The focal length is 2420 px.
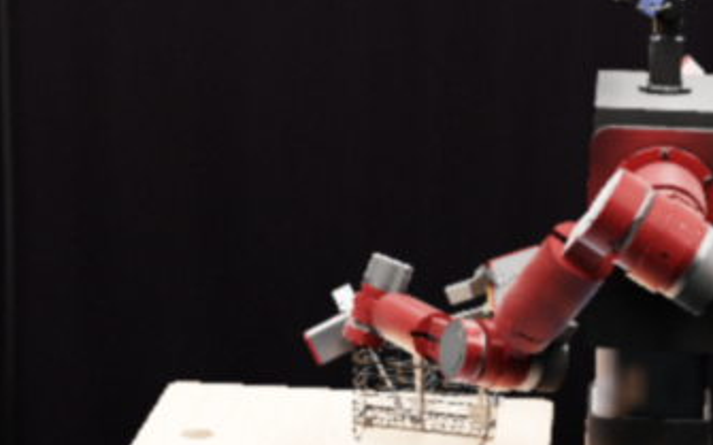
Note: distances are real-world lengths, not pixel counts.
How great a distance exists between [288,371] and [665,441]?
144.3cm

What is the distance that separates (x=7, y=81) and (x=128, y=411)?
66.4 centimetres

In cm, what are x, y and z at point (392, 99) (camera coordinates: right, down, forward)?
(6.6, -22.3, 439.2)

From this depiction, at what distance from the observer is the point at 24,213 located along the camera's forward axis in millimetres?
4442

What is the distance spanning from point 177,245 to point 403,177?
441mm

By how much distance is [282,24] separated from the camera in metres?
4.345

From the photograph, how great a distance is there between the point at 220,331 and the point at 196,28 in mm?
571

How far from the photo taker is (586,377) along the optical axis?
4472 mm

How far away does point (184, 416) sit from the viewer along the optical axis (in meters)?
3.634

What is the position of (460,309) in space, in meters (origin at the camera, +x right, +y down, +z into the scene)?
(0.193, 0.162, 4.487)

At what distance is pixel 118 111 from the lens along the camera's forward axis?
14.384 feet

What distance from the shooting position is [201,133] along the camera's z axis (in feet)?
14.550

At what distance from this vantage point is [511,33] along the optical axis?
430.1 centimetres

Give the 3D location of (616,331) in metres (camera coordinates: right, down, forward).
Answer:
(0.335, 0.140, 3.115)

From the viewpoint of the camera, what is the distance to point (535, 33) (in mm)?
4323

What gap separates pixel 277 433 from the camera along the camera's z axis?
3563 millimetres

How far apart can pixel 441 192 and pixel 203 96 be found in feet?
1.529

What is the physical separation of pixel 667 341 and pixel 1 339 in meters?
1.803
